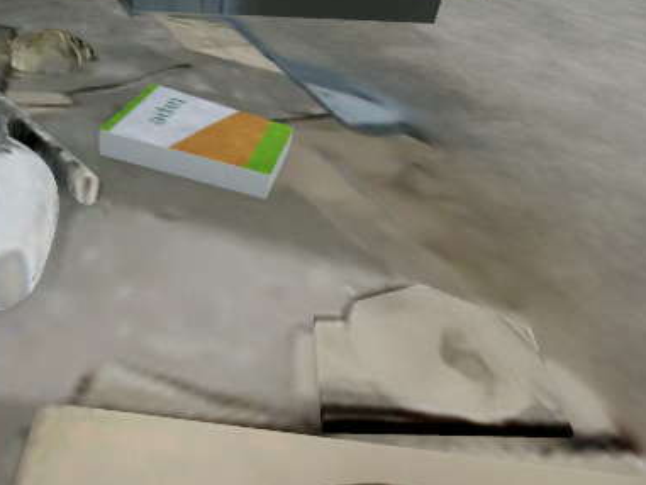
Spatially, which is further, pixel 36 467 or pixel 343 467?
pixel 343 467

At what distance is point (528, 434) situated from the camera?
9.72 inches

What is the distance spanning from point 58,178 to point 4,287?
95mm

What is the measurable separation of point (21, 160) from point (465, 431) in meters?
0.23

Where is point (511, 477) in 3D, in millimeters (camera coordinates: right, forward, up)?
(65, 213, -82)

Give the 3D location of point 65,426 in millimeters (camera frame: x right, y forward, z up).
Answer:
(-82, 190, -58)

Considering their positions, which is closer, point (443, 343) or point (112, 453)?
point (112, 453)

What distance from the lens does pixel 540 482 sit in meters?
0.21

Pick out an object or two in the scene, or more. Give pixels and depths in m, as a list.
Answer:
- mottled grey rod (78, 183): 0.303 m

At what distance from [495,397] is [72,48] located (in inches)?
14.62

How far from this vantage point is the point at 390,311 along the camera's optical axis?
28.8 cm

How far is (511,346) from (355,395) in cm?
8.8

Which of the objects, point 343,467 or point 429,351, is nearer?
point 343,467

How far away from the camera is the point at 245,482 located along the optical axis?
18.8 cm

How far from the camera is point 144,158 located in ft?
1.14

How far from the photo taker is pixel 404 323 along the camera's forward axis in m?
0.28

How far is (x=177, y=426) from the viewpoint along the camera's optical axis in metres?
0.20

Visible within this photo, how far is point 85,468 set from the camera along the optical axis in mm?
180
